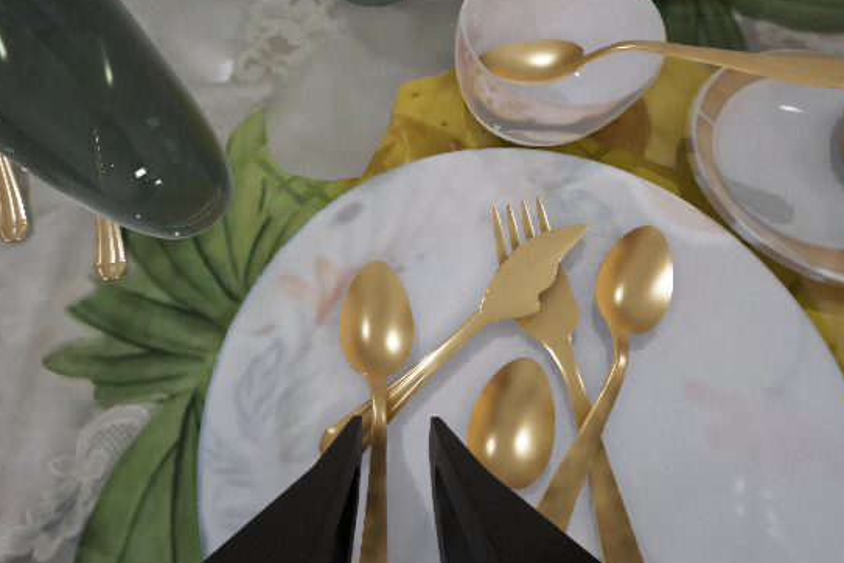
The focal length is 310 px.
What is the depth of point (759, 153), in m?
0.17
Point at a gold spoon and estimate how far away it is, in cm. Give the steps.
Pixel: (622, 276)
Opposite edges: (577, 497), (649, 225)
Apparent size = √((649 - 577)² + (497 - 225)²) = 281 px
True size ≈ 12.7 cm
Distance = focal length · true size / apparent size = 310 · 12.7 / 281 = 14.0 cm
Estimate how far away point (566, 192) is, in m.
0.15
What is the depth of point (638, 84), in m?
0.15
